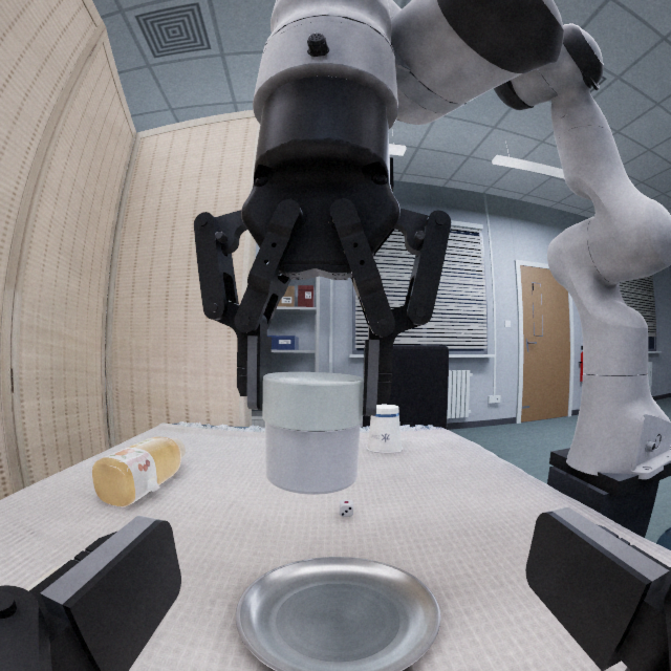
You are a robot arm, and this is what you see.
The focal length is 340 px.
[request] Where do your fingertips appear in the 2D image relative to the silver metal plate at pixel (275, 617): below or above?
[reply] In the 2D image, the fingertips are above the silver metal plate at pixel (275, 617).
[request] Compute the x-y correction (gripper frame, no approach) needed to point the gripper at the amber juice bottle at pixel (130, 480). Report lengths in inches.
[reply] You'd move 9.4 inches to the left and 4.0 inches down.
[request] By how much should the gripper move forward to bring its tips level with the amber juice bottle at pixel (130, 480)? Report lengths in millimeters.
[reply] 255 millimeters or so.
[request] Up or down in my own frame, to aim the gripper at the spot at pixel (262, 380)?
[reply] To aim directly at the spot at pixel (262, 380), the end effector must shift, in its own frame, up.
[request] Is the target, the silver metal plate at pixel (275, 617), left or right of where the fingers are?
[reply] I'd say left.
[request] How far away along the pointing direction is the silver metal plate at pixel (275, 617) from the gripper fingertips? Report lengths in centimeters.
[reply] 11.8 centimeters from the fingertips.
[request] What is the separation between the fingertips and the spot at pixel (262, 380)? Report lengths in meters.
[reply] 0.113 meters.
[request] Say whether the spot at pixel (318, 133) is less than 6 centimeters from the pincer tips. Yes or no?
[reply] no
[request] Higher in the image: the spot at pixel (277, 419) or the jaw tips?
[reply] The spot at pixel (277, 419) is higher in the image.
